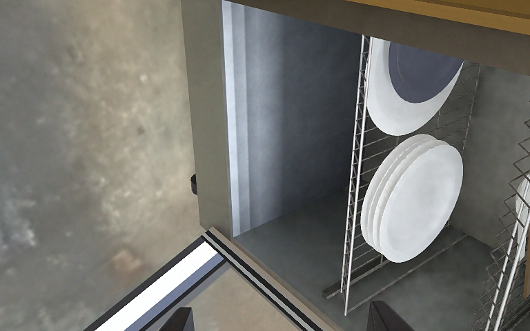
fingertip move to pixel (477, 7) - 7.4 inches right, 0.0 inches up, 15.0 inches forward
